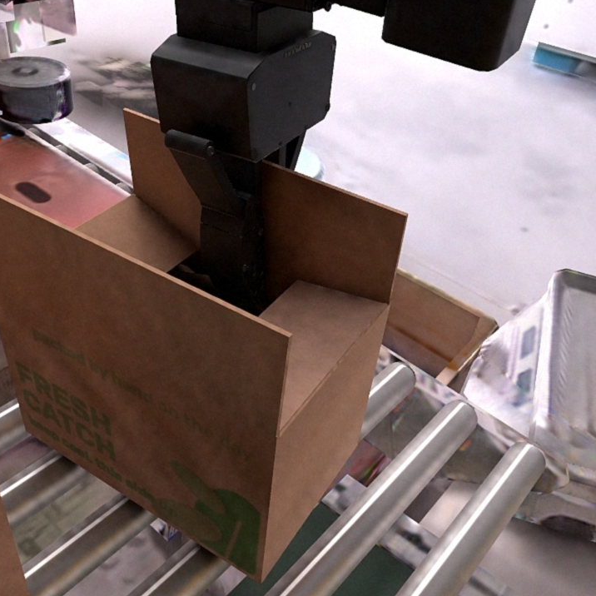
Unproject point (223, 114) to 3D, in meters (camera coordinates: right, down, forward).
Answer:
(-0.033, -0.082, 0.294)

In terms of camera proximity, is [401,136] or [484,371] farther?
[401,136]

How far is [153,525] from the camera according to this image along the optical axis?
97.7 centimetres

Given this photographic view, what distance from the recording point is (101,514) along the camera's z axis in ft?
1.245

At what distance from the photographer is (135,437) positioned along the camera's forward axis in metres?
0.336

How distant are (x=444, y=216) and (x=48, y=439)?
4.984 ft

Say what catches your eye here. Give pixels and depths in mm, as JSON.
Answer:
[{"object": "steel conveyor roller", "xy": [509, 474], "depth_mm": 436}, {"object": "brown cardboard box", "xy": [267, 422], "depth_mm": 269}]

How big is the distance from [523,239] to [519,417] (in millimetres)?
1147

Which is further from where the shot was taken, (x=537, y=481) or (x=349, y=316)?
(x=537, y=481)

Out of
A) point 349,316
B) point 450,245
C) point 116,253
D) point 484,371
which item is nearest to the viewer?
point 116,253

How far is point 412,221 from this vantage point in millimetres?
1747

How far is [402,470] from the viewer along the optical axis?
0.428 m

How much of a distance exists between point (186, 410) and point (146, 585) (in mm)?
121

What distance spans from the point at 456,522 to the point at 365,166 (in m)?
1.641

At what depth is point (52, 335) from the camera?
327 millimetres

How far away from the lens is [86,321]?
303mm

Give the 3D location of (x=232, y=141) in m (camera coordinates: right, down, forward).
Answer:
(-0.030, -0.071, 0.301)

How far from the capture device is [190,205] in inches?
15.26
